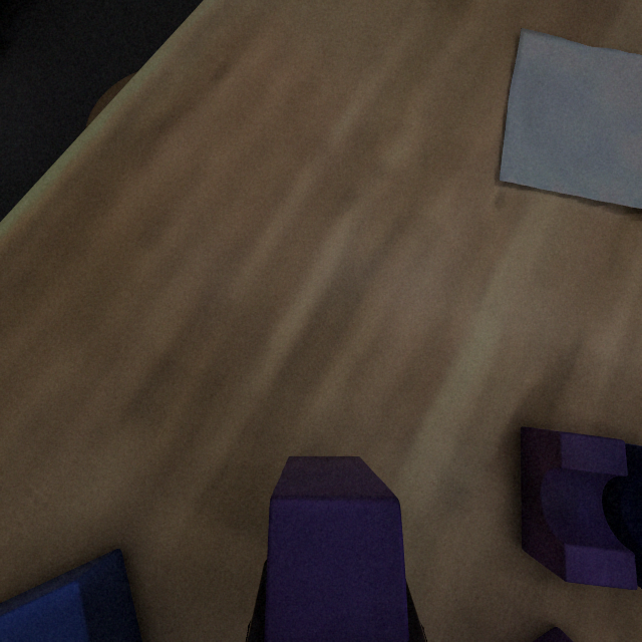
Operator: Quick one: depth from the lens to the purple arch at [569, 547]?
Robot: 6.7 inches
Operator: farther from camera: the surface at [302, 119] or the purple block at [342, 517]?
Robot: the surface at [302, 119]
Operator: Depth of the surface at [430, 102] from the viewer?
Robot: 11.2 inches
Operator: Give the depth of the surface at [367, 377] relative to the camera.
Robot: 8.9 inches
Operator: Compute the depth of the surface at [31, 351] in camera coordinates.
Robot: 8.9 inches
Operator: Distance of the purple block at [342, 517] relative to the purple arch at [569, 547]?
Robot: 6.6 inches
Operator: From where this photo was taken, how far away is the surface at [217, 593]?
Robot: 7.7 inches
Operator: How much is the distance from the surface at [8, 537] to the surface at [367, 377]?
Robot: 9.9 inches
